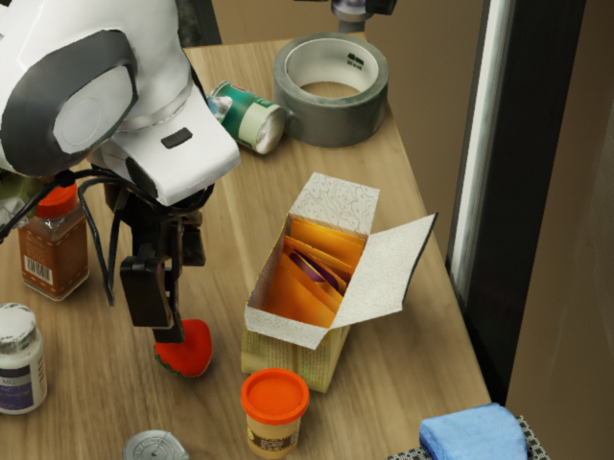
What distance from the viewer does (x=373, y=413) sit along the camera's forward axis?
1.374 meters

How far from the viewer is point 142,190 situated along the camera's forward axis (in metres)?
1.223

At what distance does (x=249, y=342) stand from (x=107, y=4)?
1.173 feet

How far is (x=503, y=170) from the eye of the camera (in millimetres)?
1404

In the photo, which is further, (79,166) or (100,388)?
(79,166)

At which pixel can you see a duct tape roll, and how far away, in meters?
(323, 128), 1.574 meters

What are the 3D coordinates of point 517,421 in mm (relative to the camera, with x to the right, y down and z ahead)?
(151, 137, 1267)

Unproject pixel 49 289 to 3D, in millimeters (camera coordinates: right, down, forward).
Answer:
(-209, 49, 1434)

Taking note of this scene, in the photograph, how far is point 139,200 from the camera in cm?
122.9

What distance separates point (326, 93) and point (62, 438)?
46.3 centimetres

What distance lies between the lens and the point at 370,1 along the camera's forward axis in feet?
5.547

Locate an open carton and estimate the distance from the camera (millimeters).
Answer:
(323, 200), 1407 millimeters

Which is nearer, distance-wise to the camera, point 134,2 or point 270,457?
point 134,2

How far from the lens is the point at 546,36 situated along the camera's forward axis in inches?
51.67

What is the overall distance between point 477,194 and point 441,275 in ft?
0.274

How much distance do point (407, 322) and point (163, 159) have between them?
1.157 ft

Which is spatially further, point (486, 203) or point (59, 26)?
point (486, 203)

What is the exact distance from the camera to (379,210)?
1536mm

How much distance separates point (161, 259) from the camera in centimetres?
124.3
